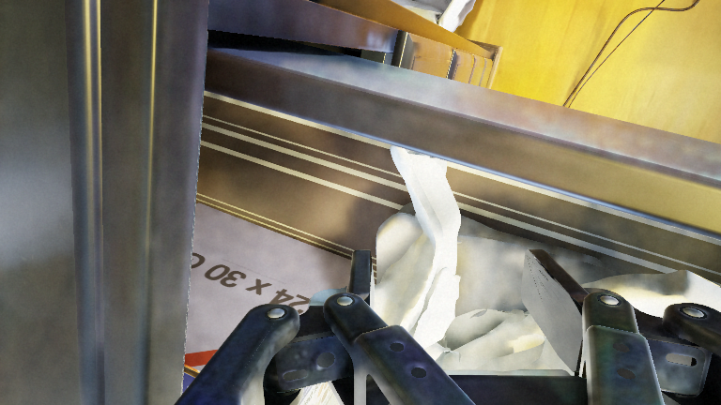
In the photo, the spot at (293, 265) is found to the left of the gripper.
In the photo, the spot at (705, 153) is found to the right of the gripper.
To face the spot at (428, 186) head-on, the hand should translate 0.002m to the left and 0.024m up.
In the gripper frame, the vertical correction needed to align with the spot at (705, 153) is 0.045m up.
The approach depth from the fingertips to the spot at (293, 265) is about 0.108m.
